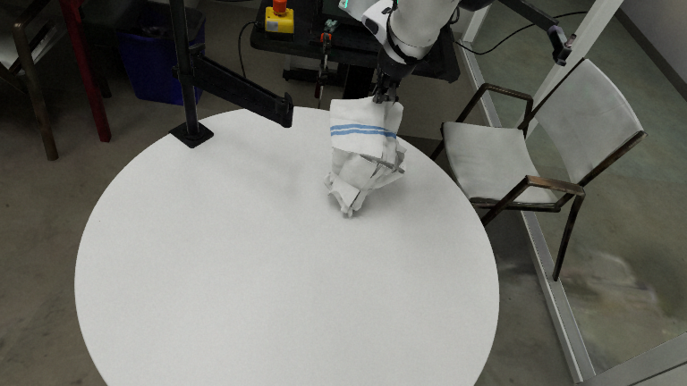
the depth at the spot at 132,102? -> 6.9 ft
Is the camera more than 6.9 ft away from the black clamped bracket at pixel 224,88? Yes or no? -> no
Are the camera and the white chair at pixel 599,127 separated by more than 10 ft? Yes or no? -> no
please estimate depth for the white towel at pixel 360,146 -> 3.0 ft
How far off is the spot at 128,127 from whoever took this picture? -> 6.5 ft
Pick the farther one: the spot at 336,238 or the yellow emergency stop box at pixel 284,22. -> the yellow emergency stop box at pixel 284,22
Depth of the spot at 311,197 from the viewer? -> 3.3 ft
